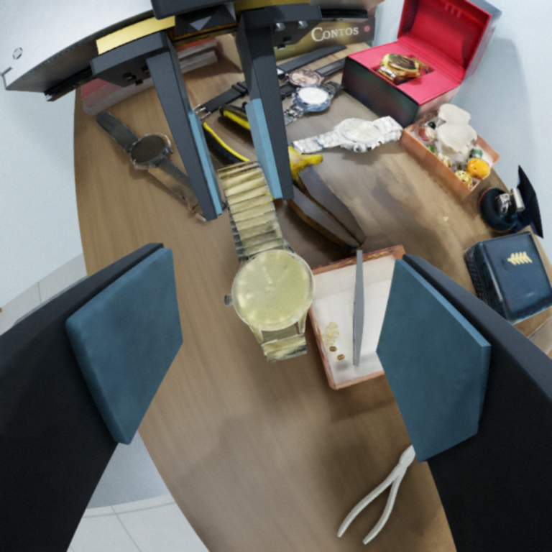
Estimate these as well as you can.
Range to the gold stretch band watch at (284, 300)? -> roughly 11.4 cm
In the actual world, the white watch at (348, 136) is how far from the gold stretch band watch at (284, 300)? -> roughly 20.6 cm
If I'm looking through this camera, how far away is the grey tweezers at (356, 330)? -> roughly 19.8 cm
